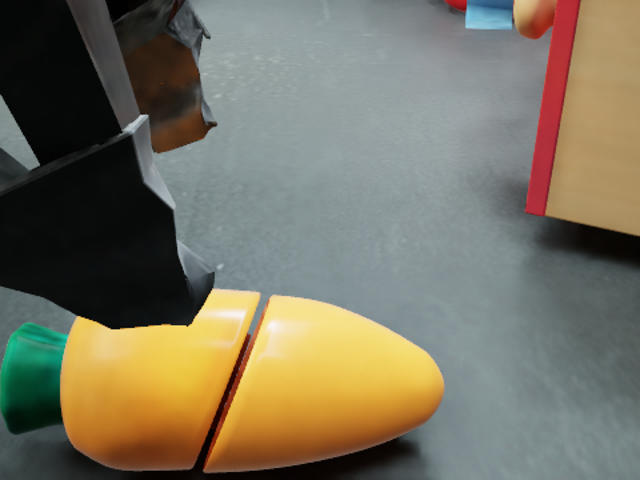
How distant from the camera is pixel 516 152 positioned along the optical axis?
283 millimetres

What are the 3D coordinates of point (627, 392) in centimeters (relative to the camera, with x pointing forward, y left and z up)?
(17.7, -6.9, -3.4)

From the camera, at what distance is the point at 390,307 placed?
20.4 centimetres

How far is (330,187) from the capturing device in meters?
0.260

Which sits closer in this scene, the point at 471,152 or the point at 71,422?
the point at 71,422

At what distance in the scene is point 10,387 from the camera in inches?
5.68

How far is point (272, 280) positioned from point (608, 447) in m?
0.094

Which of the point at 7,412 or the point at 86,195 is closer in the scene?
the point at 86,195

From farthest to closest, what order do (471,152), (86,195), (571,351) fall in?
(471,152) > (571,351) > (86,195)

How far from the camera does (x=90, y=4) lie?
78mm

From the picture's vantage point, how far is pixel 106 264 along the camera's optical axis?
0.314 ft

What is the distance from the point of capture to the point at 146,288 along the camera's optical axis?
0.101m

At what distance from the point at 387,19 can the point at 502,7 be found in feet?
0.197

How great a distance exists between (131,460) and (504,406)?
0.265 ft

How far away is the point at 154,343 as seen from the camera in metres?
0.139

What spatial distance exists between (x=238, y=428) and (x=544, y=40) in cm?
31.2

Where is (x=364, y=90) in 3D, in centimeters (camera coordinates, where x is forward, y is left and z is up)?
(33.5, -1.9, 6.3)

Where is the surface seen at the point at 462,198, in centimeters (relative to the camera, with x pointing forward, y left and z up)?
(25.4, -4.6, 1.3)

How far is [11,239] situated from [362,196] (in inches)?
6.84

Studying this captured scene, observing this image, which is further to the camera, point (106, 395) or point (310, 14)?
point (310, 14)

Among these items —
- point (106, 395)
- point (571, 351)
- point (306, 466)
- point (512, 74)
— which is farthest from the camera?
point (512, 74)

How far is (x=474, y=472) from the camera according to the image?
158 mm

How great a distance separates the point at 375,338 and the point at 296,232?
9.1cm
